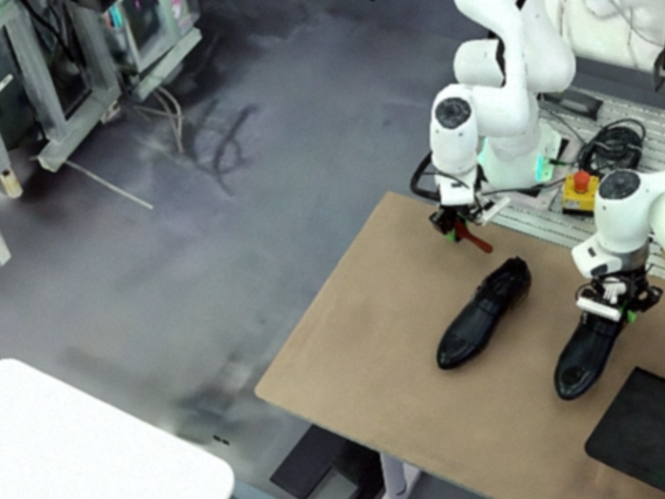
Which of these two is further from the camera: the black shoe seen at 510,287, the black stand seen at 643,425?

The black shoe

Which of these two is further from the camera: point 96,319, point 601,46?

Point 96,319

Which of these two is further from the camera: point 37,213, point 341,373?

Point 37,213

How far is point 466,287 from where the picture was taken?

About 2.33 m

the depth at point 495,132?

About 2.17 m

